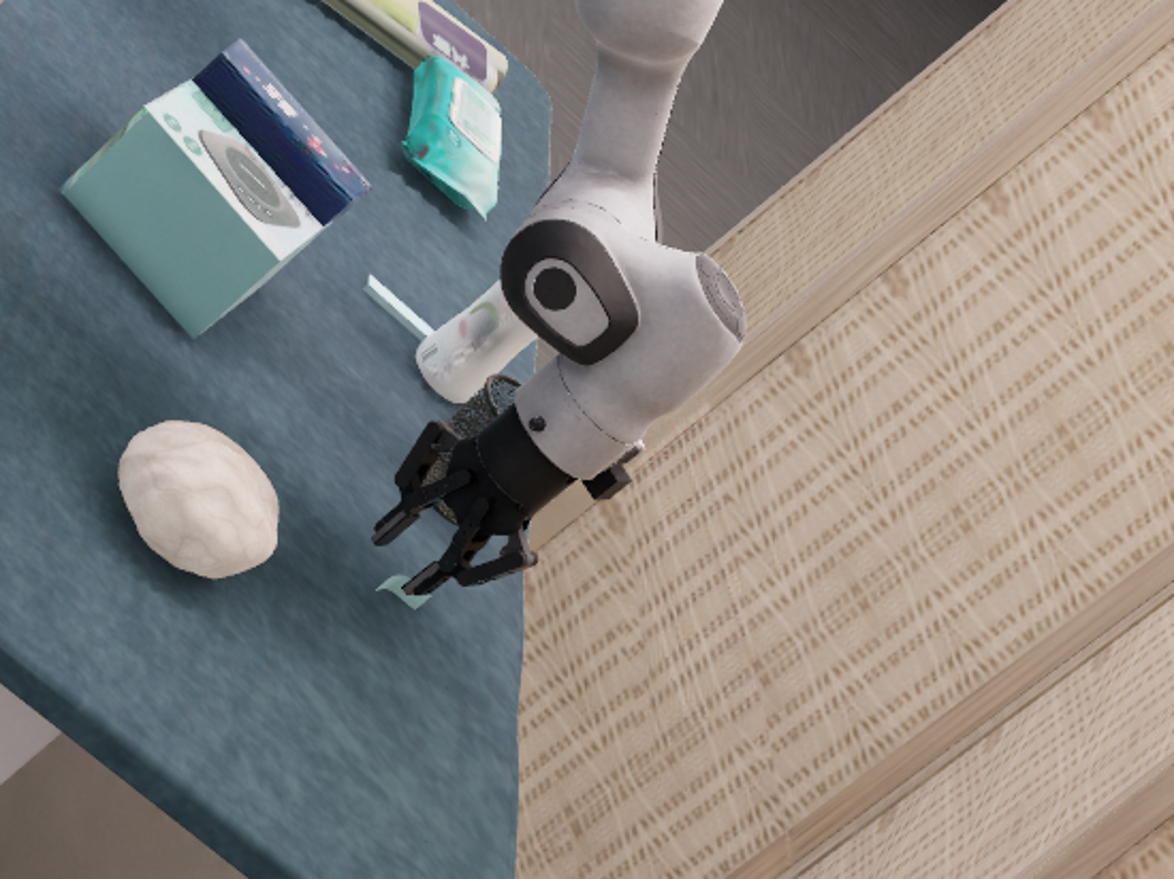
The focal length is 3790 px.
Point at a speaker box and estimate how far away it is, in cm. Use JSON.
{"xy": [169, 158], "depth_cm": 292.9}
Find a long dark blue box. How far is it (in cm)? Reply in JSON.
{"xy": [308, 176], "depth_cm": 301.3}
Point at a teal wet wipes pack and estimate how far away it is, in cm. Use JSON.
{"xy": [440, 109], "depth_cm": 350.8}
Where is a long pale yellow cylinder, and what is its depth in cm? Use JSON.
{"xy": [385, 5], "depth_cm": 360.4}
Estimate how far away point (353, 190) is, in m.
3.017
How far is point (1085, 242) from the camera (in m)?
3.737
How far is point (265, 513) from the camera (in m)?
2.710
